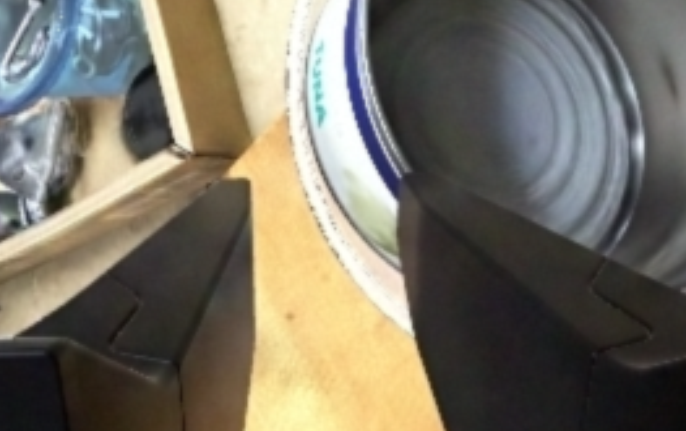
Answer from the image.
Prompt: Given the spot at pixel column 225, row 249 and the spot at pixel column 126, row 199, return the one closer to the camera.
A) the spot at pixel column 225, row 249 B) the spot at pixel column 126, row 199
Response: A

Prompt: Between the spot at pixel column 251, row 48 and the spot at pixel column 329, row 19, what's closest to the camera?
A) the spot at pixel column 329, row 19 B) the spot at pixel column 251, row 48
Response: A

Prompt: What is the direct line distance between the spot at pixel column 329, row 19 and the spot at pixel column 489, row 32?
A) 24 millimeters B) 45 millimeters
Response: B

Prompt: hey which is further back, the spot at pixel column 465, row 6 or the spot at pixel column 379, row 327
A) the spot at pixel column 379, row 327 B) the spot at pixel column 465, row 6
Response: A

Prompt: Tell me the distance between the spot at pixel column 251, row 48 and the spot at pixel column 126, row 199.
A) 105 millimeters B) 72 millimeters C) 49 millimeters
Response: B

